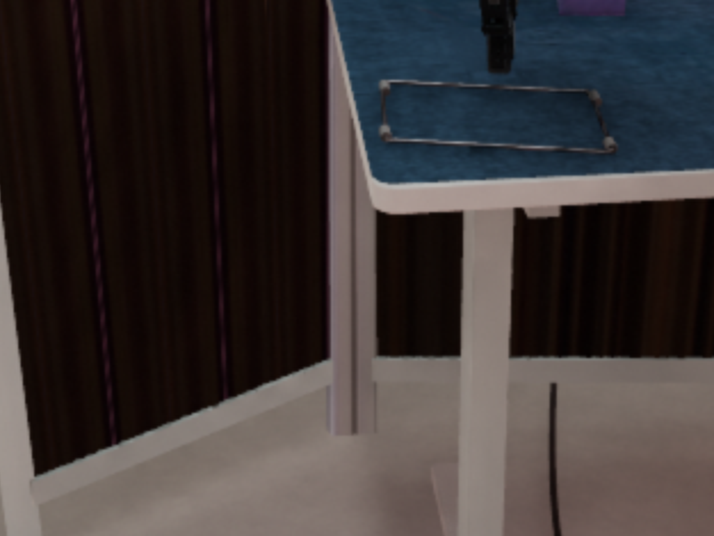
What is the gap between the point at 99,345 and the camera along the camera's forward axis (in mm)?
2034

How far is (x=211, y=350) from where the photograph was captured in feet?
7.057

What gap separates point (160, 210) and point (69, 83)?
21.9 cm

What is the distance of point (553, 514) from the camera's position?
2.158 m

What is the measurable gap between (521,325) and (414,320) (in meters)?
0.149

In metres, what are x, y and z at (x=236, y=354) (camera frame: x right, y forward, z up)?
(-0.161, 2.184, -0.115)

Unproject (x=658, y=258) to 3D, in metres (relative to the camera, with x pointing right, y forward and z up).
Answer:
(0.409, 2.217, 0.012)

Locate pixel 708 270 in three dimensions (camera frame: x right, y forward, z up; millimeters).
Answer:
(478, 2222, -3)

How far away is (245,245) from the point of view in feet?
6.966

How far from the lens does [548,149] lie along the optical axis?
142.8cm

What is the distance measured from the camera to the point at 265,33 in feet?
6.617

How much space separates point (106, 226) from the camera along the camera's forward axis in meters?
1.978

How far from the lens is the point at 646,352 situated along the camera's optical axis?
2284mm

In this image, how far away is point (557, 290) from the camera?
2.244 metres

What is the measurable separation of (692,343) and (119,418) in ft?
2.611
